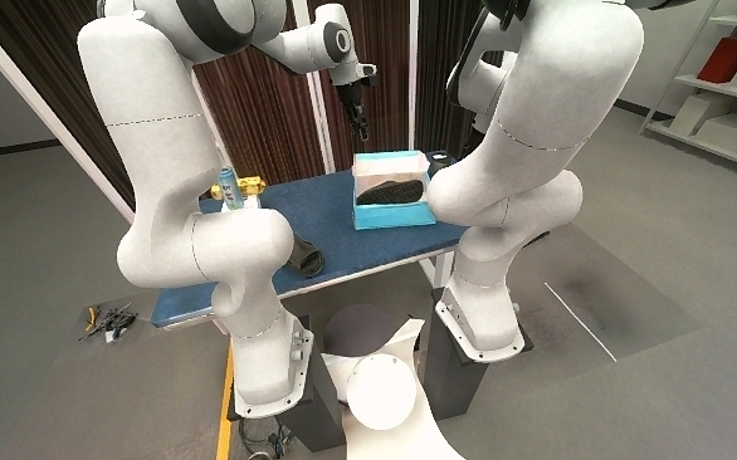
* **point (x=551, y=92) distance from lens:** 26 cm.
* **camera distance point (x=346, y=229) minus point (x=228, y=313):** 51 cm.
* **point (x=315, y=415) range from camera:** 85 cm.
* **point (x=438, y=375) observed depth:** 92 cm.
